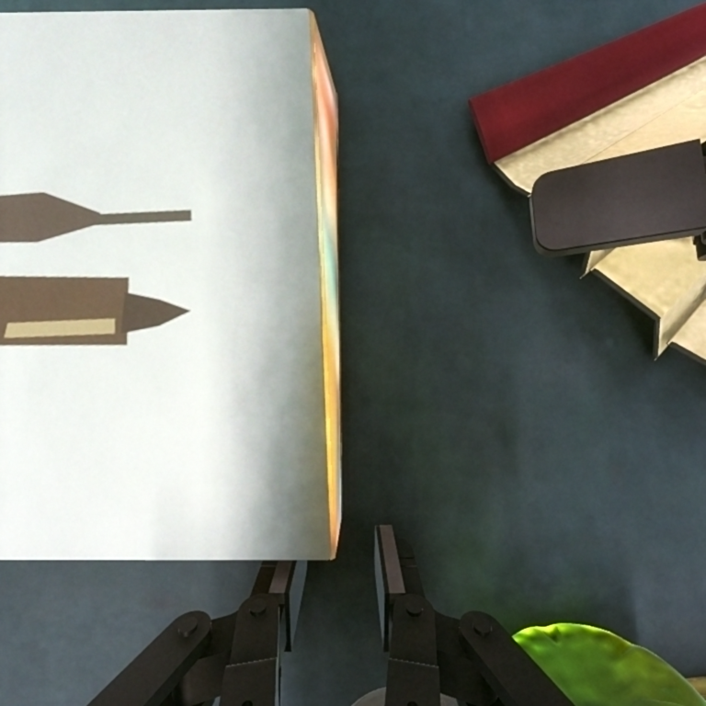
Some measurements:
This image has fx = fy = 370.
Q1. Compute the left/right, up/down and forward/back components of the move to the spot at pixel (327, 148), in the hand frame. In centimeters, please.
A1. Looks like 0.5 cm to the left, 16.3 cm up and 3.3 cm forward.

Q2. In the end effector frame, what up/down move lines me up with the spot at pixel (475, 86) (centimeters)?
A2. The spot at pixel (475, 86) is 20.5 cm up.

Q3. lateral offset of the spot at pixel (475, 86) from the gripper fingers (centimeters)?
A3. About 6.6 cm to the right.

